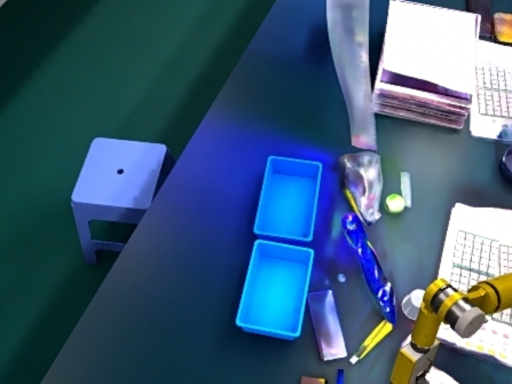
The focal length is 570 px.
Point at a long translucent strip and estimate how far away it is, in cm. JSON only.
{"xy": [352, 14], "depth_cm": 219.8}
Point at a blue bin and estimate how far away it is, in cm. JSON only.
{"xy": [283, 214], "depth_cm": 169.4}
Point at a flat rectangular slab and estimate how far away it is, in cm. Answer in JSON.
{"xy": [328, 336], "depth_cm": 148.3}
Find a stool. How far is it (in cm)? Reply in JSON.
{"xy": [126, 197], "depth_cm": 209.3}
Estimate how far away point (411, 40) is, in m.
1.918
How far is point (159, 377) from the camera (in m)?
1.427
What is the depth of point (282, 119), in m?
1.904
